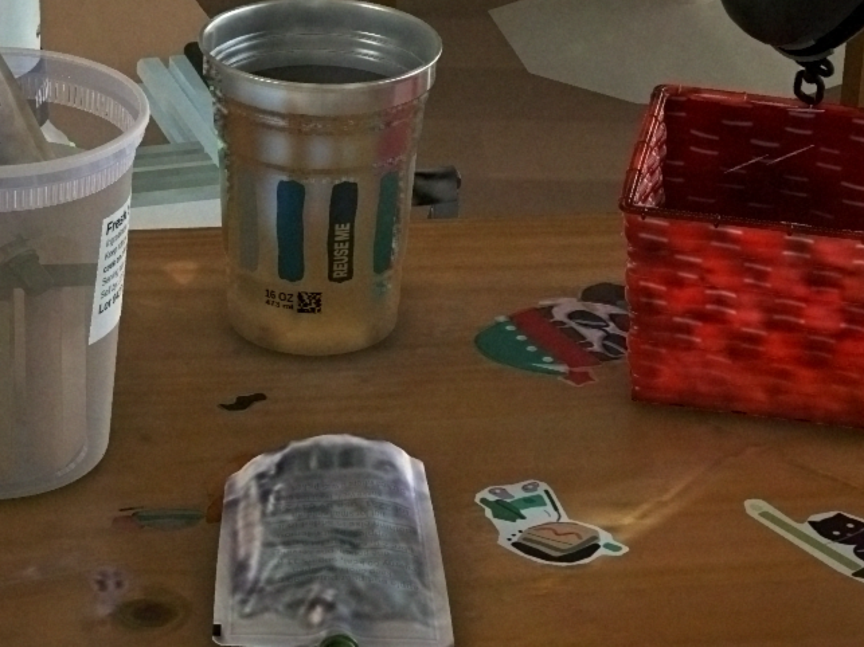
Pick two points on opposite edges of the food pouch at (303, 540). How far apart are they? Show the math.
Real span: about 7.8 cm
Edge pixels: (219, 540), (439, 540)
Apparent span = 439 - 219 = 220 px
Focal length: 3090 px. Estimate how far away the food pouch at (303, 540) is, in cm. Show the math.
Distance from the camera = focal length * real span / apparent span = 3090 * 7.8 / 220 = 109.6 cm
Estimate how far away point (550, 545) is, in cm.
111.9
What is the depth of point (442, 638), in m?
1.04
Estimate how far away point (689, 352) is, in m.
1.21
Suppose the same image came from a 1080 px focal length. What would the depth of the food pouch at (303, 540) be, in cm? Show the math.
Distance from the camera = focal length * real span / apparent span = 1080 * 7.8 / 220 = 38.3 cm
